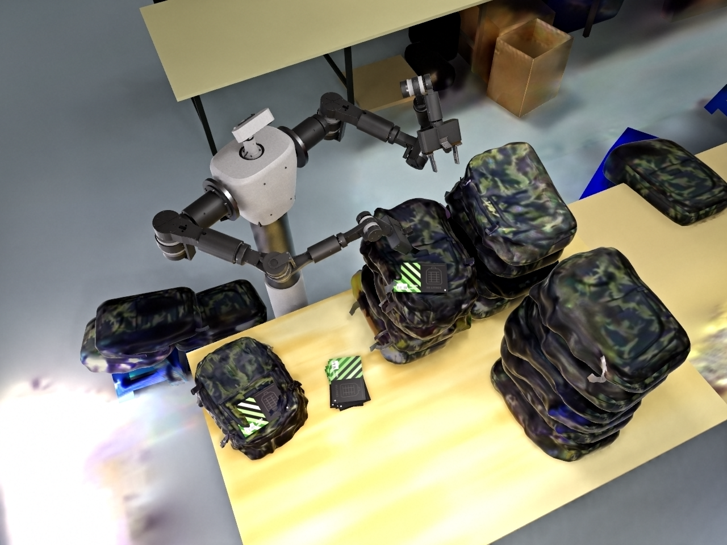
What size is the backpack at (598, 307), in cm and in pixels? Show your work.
Physical span ≈ 46.7 cm
Edge pixels: (561, 261), (658, 381)
Apparent span = √((658 − 561)² + (381 − 261)²) = 154 px
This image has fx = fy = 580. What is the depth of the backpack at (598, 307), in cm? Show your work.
Depth = focal length × physical span / apparent span = 580 × 46.7 / 154 = 175.9 cm
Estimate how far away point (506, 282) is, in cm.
229.3
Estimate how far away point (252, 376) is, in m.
2.330
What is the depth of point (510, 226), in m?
2.161
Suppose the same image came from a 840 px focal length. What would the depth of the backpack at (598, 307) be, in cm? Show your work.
Depth = focal length × physical span / apparent span = 840 × 46.7 / 154 = 254.7 cm
